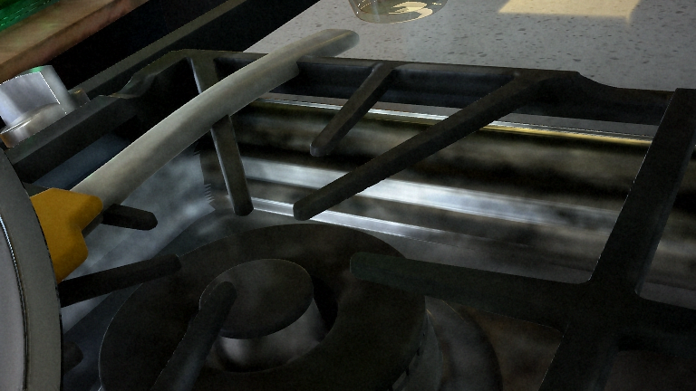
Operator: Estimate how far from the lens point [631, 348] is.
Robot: approx. 20.1 centimetres
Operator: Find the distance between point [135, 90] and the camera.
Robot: approx. 40.4 centimetres
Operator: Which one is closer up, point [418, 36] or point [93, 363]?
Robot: point [93, 363]
